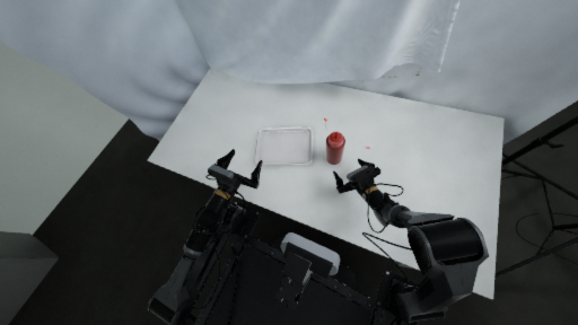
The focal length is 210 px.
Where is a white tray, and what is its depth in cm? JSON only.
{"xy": [285, 142], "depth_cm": 95.8}
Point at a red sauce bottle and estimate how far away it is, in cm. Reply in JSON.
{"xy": [331, 150], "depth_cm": 76.7}
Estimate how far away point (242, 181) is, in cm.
66.0
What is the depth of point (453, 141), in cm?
84.7
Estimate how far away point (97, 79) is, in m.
1.125
